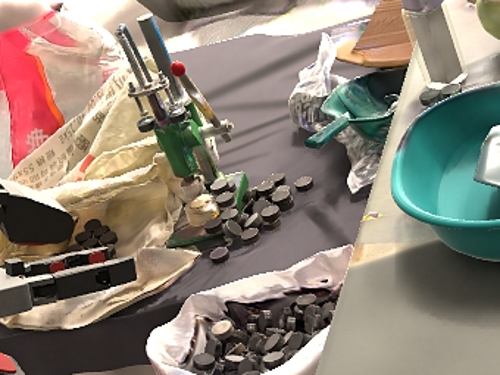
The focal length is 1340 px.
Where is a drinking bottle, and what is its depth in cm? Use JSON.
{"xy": [430, 55], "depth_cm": 209.2}
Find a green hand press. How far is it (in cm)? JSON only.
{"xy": [188, 230], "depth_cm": 237.7}
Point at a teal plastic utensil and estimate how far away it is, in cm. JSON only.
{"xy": [350, 109], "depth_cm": 248.2}
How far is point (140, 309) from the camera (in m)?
2.261
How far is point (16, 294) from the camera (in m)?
2.111
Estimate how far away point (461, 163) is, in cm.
187.3
